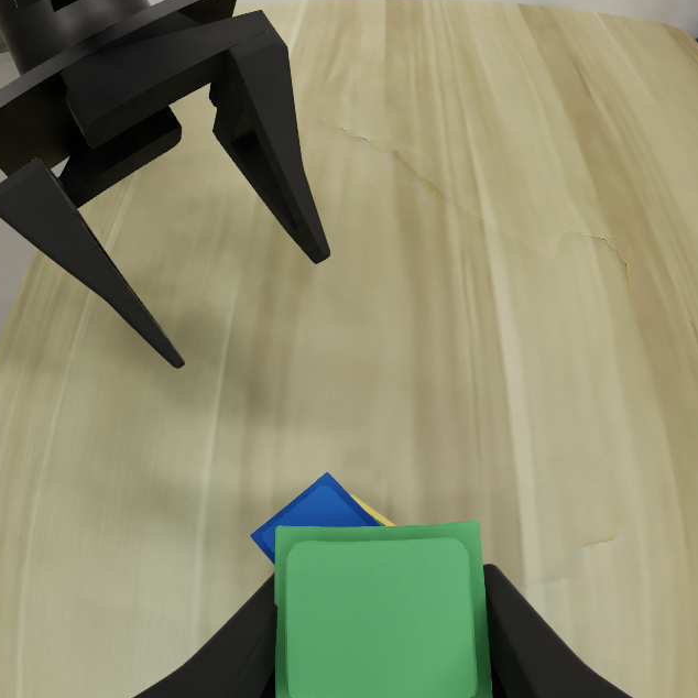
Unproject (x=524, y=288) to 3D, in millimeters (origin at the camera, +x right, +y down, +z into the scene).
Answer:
(97, -31, 266)

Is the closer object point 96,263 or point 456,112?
point 96,263

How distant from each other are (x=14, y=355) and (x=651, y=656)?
1.219 ft

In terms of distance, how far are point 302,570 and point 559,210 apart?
284 millimetres

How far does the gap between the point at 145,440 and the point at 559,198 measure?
28.1 centimetres

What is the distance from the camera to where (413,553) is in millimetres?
70

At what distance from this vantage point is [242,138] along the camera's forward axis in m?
0.186

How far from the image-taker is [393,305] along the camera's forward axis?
0.267 metres

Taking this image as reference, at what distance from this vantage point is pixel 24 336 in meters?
0.271

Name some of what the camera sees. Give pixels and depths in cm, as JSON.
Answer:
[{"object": "green square brick", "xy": [381, 587], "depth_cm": 6.8}]

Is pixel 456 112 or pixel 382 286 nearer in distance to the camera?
pixel 382 286

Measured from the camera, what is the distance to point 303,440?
0.781 ft

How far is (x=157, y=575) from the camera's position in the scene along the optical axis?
0.212 metres

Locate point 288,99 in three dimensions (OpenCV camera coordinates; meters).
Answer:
(-0.021, -0.079, 0.148)

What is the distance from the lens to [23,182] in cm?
11.5

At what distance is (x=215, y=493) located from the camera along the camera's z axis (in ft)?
0.750

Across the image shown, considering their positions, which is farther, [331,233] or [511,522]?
[331,233]

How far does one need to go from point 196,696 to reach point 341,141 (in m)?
0.333
